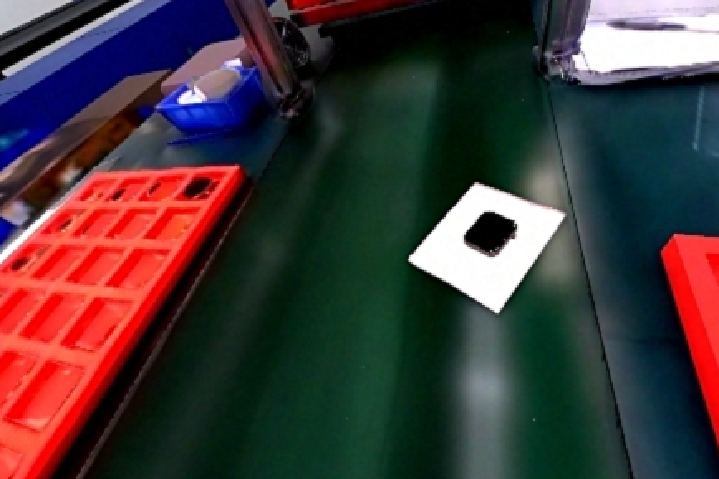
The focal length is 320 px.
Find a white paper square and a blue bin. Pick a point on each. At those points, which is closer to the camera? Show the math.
White paper square: pixel (466, 262), depth ~ 29.0 cm
Blue bin: pixel (181, 106), depth ~ 55.6 cm
Compare the depths: 29.0 < 55.6
Answer: white paper square
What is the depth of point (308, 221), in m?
0.379
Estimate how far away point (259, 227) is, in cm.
39.3
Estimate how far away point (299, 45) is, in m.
0.682
